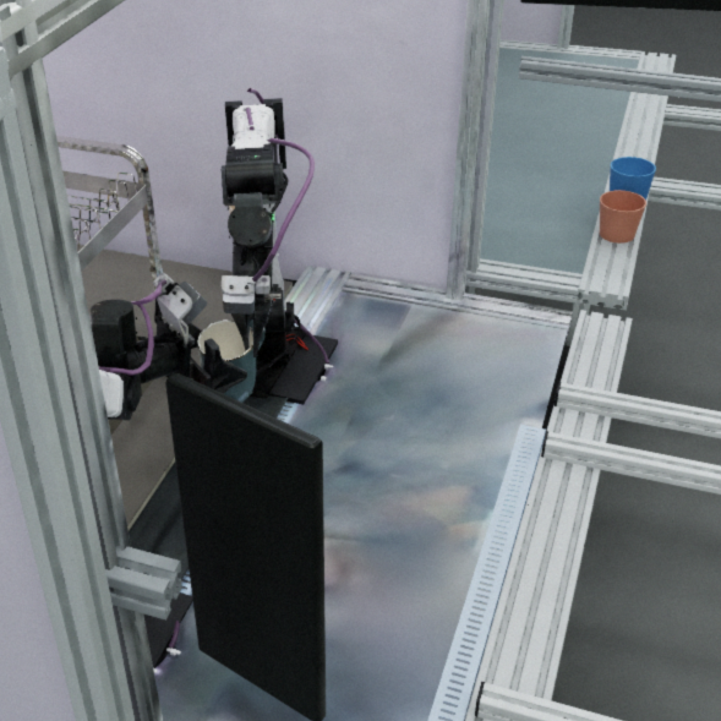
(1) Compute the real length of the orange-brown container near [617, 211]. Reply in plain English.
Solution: around 0.1 m
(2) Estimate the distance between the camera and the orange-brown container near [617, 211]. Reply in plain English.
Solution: I'd say 2.0 m.
